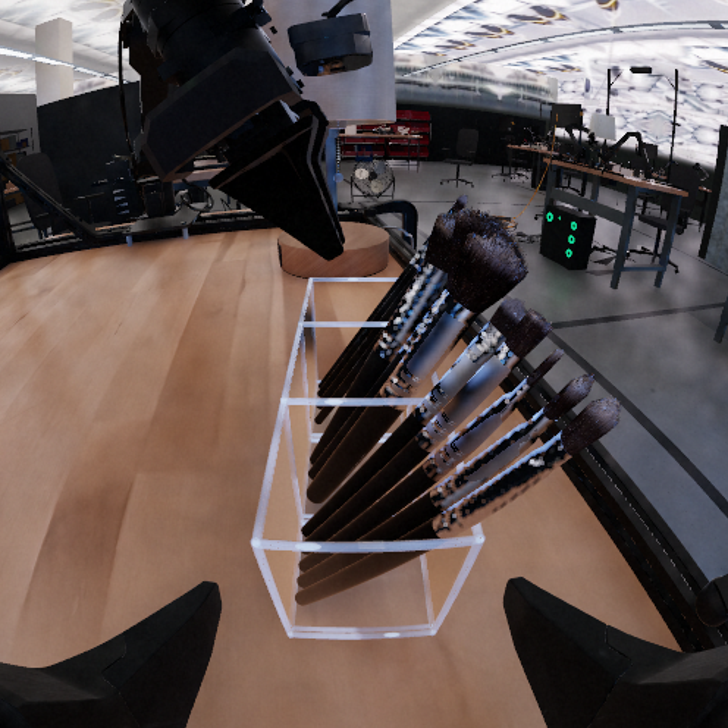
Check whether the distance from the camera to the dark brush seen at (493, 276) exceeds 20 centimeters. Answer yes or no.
No.
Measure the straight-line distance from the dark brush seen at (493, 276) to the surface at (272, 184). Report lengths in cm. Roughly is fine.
12
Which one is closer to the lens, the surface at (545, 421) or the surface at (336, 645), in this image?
surface at (545, 421)
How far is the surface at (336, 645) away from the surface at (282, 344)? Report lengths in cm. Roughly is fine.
24
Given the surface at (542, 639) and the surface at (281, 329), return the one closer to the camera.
surface at (542, 639)
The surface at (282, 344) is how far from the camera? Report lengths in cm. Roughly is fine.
33
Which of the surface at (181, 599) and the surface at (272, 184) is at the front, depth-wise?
surface at (181, 599)
